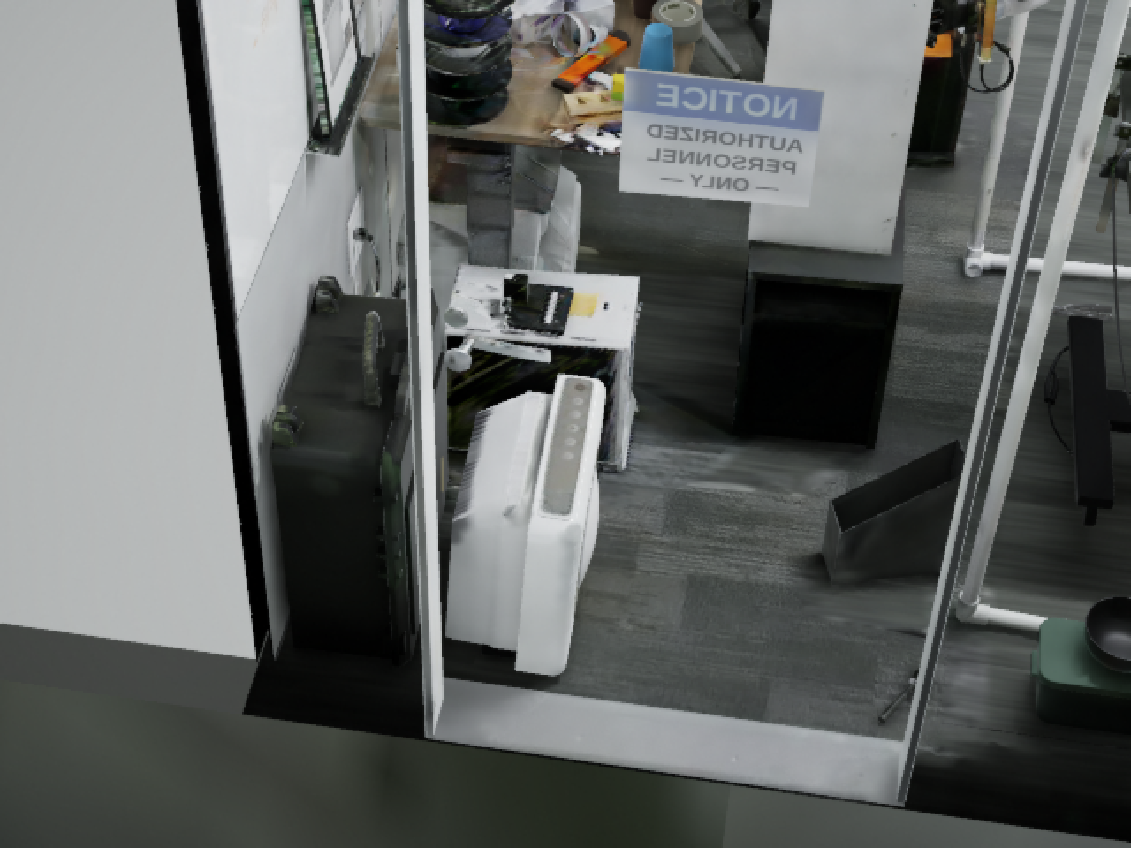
what length is the white air purifier
[meters]
about 0.53m
Estimate how far from the lens the night stand is. [meters]
about 4.58m
How far apart, point to point, are the black framed panel @ (340, 29) and the white air purifier @ (539, 440) (meters)?
about 0.85m
What's the camera's distance to the white air purifier (meters)?
about 4.07m
